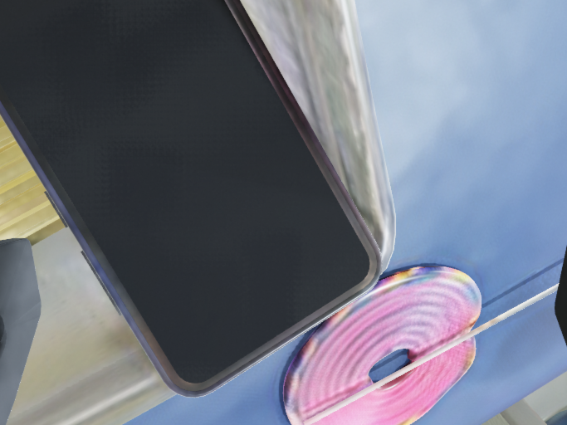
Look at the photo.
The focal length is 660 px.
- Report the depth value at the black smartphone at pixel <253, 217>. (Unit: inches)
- 7.9 in.
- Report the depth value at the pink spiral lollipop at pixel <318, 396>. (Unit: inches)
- 16.0 in.
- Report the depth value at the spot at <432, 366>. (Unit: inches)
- 17.3 in.
